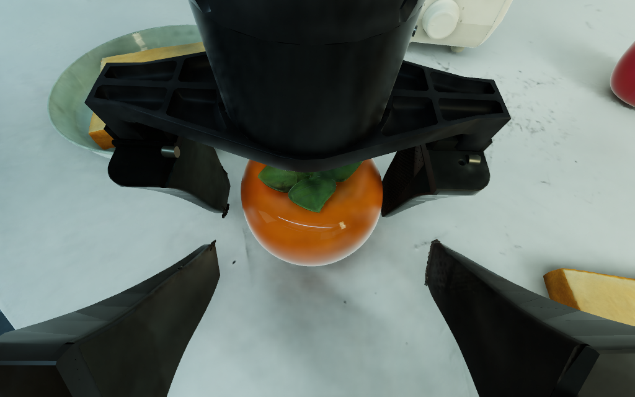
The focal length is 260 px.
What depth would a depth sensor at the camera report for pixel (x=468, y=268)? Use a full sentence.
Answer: Along the camera's viewing axis, pixel (x=468, y=268) is 9.4 centimeters out.
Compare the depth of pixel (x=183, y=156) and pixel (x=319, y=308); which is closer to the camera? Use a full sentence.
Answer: Comparing how far pixel (x=183, y=156) and pixel (x=319, y=308) are from the camera, the nearer is pixel (x=183, y=156).
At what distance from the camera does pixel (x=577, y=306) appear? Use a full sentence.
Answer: As far as I can tell, pixel (x=577, y=306) is 14.2 centimeters from the camera.
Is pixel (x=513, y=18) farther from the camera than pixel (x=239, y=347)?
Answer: yes
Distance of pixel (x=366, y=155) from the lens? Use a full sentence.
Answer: Pixel (x=366, y=155) sits 8.5 centimeters from the camera.
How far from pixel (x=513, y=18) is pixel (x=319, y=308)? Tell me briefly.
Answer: Straight-line distance, pixel (x=319, y=308) to pixel (x=513, y=18): 45.6 centimeters.
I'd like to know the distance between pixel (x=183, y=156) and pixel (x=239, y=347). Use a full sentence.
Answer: The distance from pixel (x=183, y=156) to pixel (x=239, y=347) is 10.5 centimeters.
